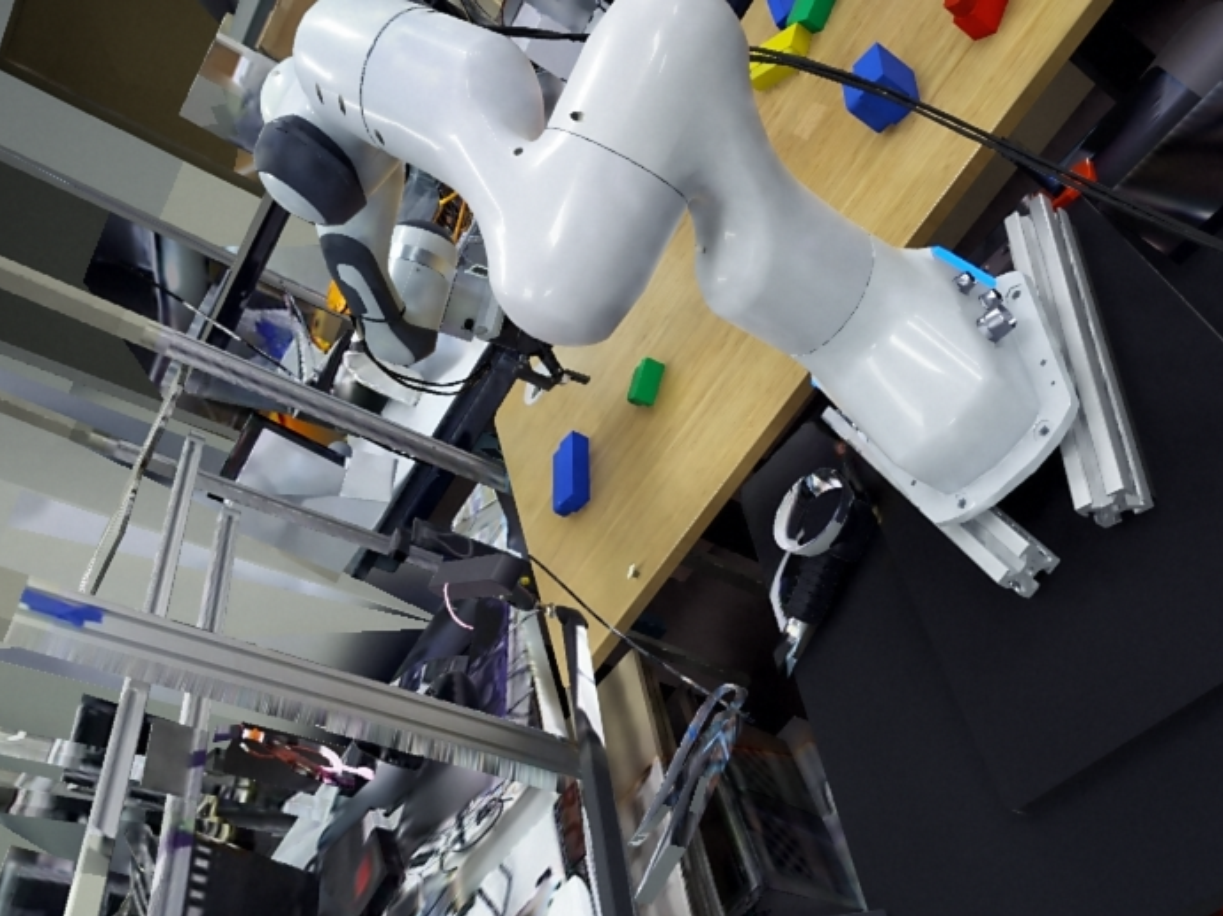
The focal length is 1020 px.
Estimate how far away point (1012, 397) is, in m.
0.72
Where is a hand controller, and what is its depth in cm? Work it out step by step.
Pixel: (833, 534)
Endpoints: (774, 521), (845, 562)
Apparent size = √((845 - 774)² + (562 - 521)²) = 82 px
Real size ≈ 8.2 cm
Distance = focal length · real size / apparent size = 1020 · 8.2 / 82 = 102.0 cm
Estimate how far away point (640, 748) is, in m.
1.64
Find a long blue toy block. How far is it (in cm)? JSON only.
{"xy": [576, 488], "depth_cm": 152.3}
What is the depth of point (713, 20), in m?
0.65
